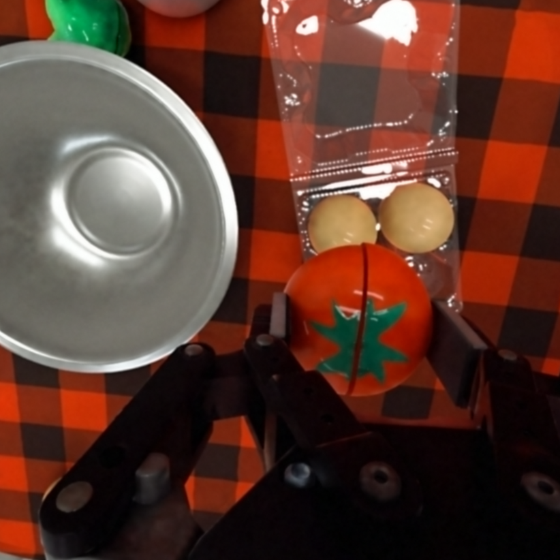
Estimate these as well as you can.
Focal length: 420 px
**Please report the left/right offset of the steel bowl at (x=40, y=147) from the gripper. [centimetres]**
20.2 centimetres to the left

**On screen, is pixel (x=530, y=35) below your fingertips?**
No

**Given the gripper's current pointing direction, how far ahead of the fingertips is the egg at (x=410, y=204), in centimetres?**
Approximately 9.3 centimetres

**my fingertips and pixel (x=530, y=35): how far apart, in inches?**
Approximately 9.3 inches

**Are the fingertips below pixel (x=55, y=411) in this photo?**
No

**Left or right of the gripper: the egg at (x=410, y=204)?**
Right

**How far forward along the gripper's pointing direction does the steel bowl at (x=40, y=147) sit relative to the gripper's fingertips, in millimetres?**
Approximately 140 millimetres

